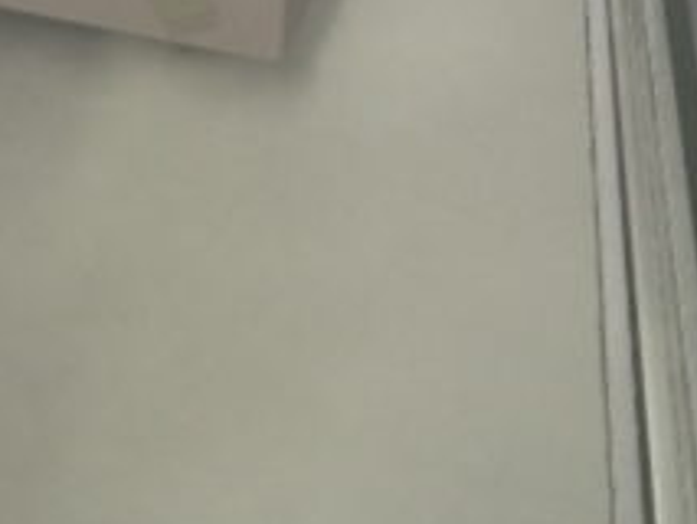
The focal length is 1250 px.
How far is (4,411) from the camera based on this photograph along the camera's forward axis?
457mm

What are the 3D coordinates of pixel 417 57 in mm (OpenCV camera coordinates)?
(33, -99, 616)

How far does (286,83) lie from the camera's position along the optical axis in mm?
596

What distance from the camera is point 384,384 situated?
0.48 m

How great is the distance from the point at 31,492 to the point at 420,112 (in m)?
0.26

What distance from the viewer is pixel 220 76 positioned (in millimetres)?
596

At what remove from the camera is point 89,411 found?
461 mm

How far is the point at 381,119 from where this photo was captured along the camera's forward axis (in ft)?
1.91

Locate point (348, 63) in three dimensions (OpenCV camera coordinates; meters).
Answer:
(0.000, -0.096, 0.609)

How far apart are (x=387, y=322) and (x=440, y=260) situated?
41 mm

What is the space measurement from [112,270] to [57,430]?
0.266ft

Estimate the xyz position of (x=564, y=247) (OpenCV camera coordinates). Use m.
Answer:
(0.089, -0.006, 0.537)

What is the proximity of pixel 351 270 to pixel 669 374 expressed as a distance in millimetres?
150

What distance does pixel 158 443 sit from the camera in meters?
0.45

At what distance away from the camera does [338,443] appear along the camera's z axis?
1.512ft

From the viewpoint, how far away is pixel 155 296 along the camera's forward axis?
1.643 feet
